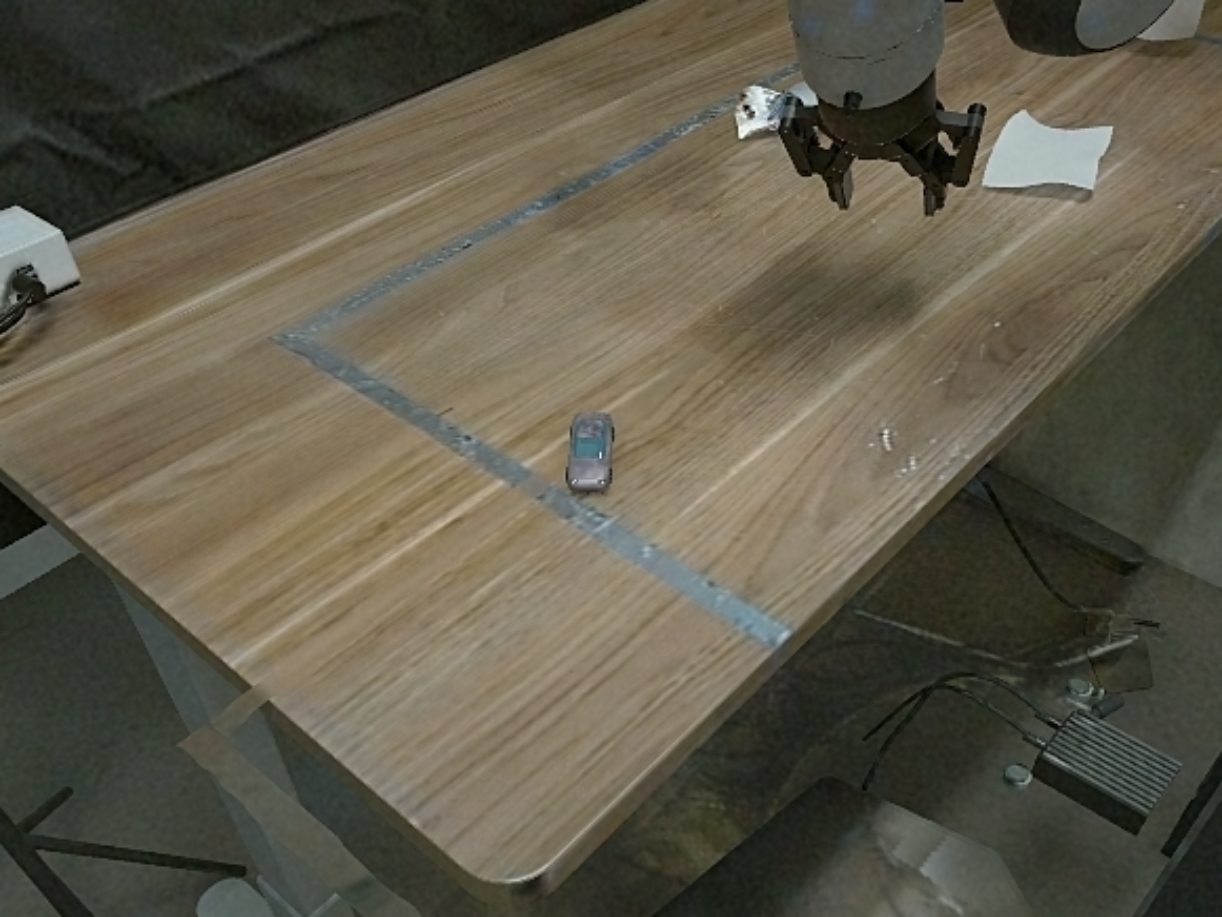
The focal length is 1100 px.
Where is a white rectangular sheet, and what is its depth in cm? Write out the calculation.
Position in the image: (1035, 146)
Opposite edges: (995, 145), (1097, 165)
Span in the image = sqrt((1097 - 995)**2 + (165 - 145)**2) = 104 px
Physical span ~ 9.5 cm
Distance = focal length * physical span / span in the image = 1100 * 9.5 / 104 = 100.5 cm
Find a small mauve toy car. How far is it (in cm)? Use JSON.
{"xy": [589, 430], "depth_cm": 72.0}
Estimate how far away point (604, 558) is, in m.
0.665
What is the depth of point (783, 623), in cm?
62.7
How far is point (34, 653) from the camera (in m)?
1.775
